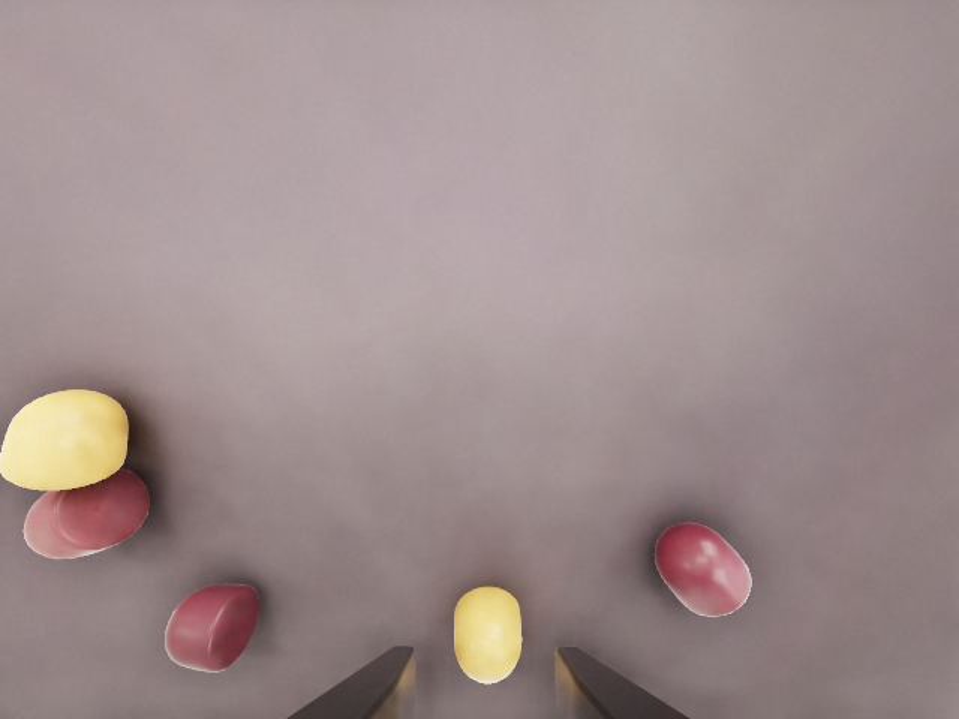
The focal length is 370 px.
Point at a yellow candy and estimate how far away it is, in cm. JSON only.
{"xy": [490, 634], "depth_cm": 6.4}
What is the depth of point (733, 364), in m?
0.061
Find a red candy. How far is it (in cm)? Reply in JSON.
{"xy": [87, 507], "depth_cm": 5.7}
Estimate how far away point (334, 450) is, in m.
0.064
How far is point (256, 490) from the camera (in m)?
0.067
